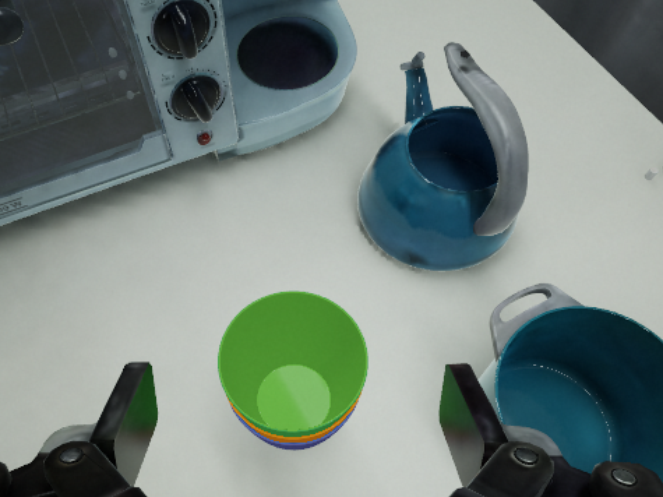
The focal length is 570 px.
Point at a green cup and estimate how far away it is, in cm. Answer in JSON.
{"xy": [314, 376], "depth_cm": 37.0}
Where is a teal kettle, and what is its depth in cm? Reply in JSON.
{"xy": [462, 176], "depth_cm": 47.1}
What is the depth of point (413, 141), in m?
0.469
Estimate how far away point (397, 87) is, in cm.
51.4
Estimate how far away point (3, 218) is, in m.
0.417
